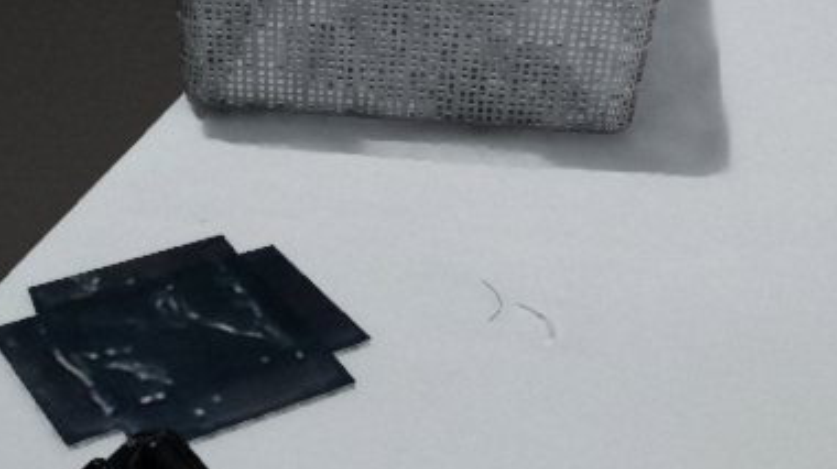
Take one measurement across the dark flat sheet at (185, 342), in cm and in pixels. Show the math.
Real size ≈ 15.3 cm
Edges: (24, 387), (333, 301)
Size in pixels = sqrt((333 - 24)^2 + (387 - 301)^2) = 321 px
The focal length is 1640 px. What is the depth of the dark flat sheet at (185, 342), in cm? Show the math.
Depth = focal length * real size / size in pixels = 1640 * 15.3 / 321 = 78.2 cm
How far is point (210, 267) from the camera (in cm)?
84.5
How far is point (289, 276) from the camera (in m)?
0.842
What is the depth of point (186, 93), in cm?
101.6
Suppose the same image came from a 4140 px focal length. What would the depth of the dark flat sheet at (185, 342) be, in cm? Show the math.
Depth = focal length * real size / size in pixels = 4140 * 15.3 / 321 = 197.3 cm
